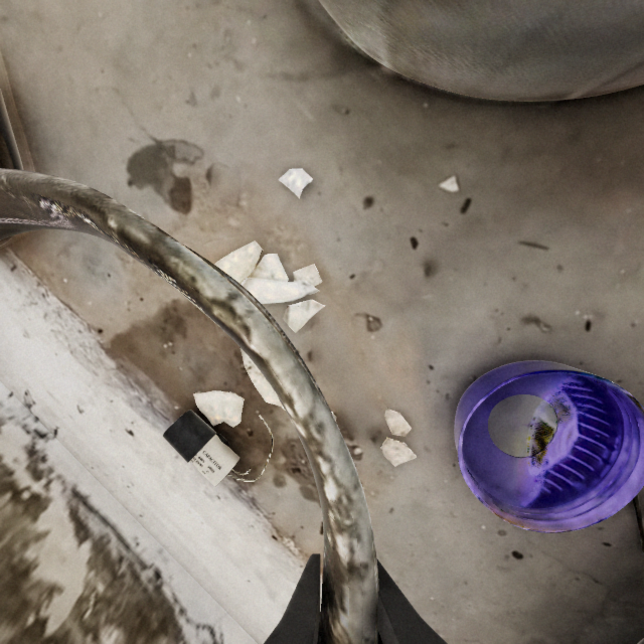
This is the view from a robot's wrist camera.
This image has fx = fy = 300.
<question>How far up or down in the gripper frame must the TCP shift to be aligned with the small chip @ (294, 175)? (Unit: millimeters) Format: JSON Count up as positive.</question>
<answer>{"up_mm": 177}</answer>
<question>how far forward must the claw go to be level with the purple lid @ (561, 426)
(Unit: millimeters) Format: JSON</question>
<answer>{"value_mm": 105}</answer>
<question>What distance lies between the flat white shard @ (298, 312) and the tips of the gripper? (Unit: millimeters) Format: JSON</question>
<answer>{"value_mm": 155}</answer>
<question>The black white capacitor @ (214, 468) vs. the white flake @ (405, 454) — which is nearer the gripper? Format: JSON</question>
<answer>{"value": "white flake"}</answer>
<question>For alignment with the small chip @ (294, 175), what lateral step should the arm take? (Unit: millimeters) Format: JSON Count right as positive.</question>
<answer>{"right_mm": -26}</answer>
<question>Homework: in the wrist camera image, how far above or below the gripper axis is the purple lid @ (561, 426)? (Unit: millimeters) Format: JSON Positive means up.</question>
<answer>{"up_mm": 5}</answer>
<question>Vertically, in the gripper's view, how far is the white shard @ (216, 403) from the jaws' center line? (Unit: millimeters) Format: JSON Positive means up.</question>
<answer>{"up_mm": 6}</answer>
